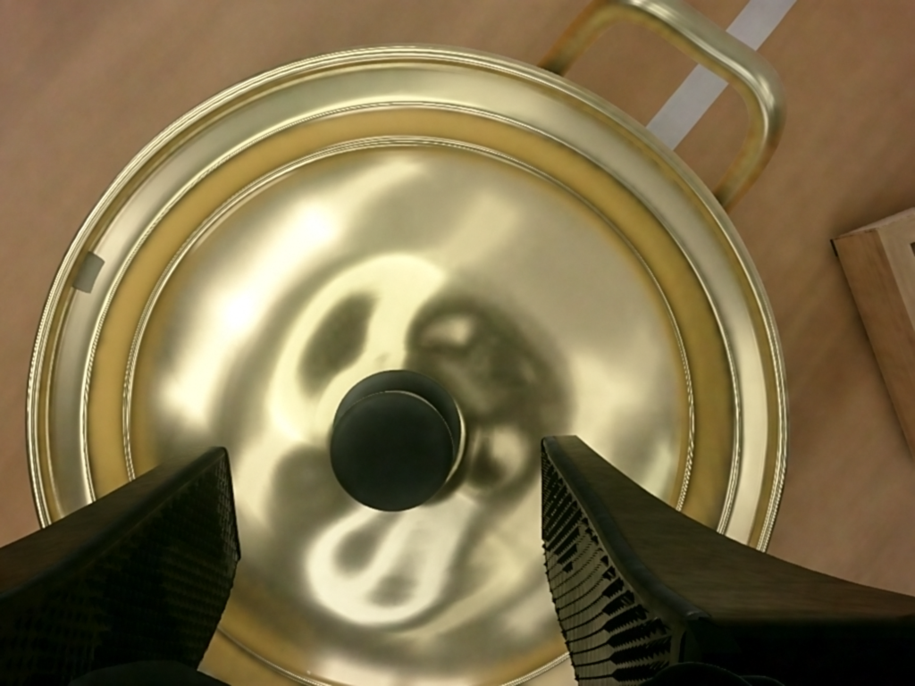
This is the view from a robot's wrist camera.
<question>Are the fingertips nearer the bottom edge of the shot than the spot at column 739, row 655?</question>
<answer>no</answer>
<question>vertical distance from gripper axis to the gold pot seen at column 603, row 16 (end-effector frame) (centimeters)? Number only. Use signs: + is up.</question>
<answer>8.0</answer>
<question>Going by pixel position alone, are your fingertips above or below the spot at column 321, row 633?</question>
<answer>above</answer>
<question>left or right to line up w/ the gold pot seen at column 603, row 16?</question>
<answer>right</answer>
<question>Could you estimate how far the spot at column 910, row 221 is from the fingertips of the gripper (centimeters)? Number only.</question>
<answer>17.4</answer>
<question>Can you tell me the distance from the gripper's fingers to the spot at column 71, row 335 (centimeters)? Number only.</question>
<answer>8.7</answer>
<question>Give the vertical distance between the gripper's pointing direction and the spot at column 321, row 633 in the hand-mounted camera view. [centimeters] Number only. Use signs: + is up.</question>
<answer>-5.2</answer>
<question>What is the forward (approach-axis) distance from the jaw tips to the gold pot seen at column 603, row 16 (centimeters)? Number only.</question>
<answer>4.8</answer>
